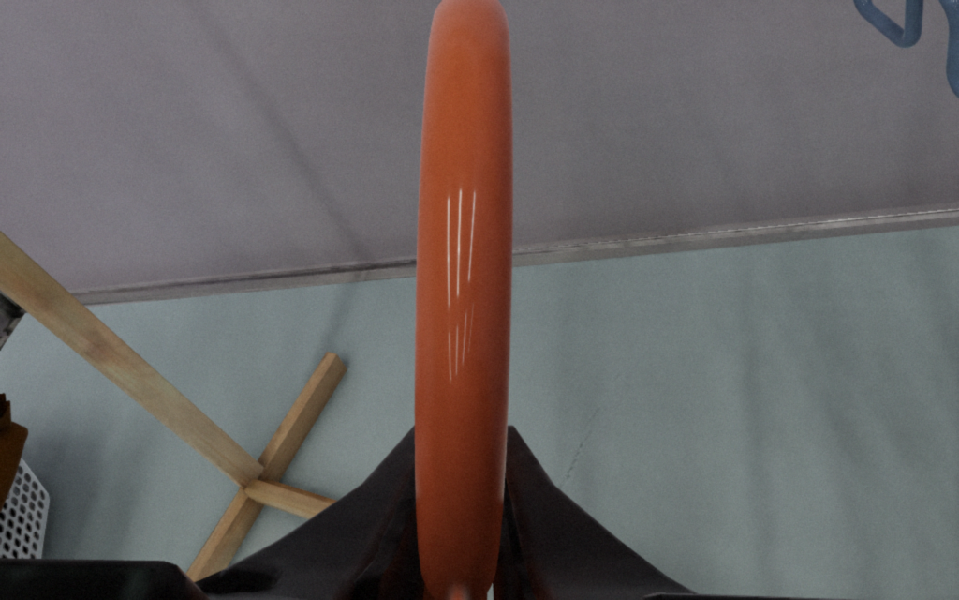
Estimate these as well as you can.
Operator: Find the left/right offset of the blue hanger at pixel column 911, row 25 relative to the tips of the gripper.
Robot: right: 4.9 in
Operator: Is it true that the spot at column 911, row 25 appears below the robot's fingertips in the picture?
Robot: no
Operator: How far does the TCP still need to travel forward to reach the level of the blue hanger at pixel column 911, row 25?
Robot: ~5.0 in
